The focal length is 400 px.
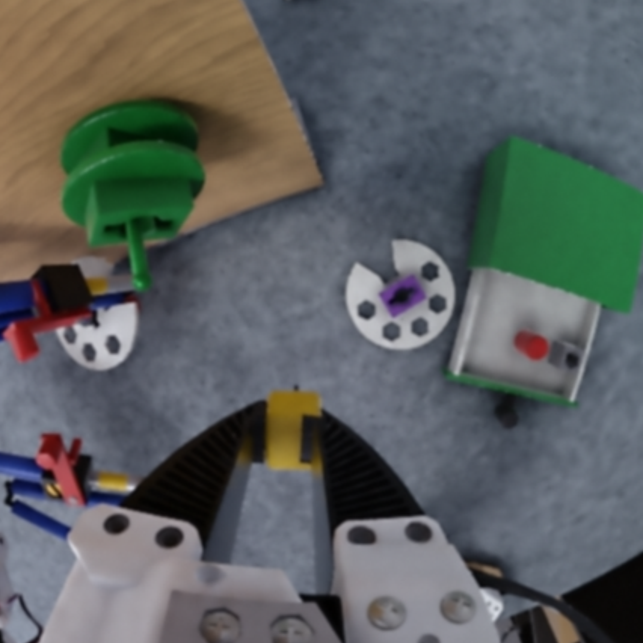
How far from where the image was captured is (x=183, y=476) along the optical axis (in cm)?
7.6

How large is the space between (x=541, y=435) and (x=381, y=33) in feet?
0.931

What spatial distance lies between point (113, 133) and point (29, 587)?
52.9cm

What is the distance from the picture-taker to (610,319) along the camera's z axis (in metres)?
0.222

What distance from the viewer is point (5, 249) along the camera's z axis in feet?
0.409

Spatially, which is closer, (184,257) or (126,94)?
(126,94)

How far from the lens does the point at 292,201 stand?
232mm

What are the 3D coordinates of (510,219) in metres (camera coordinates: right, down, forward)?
(0.092, -0.051, 0.178)

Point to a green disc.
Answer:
(157, 198)

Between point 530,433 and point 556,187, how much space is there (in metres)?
0.158

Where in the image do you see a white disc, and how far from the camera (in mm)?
(361, 276), 231 mm

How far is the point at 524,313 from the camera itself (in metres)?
0.219

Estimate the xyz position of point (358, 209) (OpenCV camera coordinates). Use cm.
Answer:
(2.2, -6.6, 22.9)

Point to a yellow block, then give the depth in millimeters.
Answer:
(287, 414), 107 millimeters

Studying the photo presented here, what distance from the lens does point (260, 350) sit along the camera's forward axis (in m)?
0.246

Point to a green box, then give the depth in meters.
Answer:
(571, 255), 0.177 meters

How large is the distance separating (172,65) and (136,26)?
1.7 centimetres

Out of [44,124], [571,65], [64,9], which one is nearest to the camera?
[64,9]

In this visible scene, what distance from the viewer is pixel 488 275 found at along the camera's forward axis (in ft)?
0.718

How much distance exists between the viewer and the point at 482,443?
0.791ft

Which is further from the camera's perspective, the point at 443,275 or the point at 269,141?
the point at 443,275
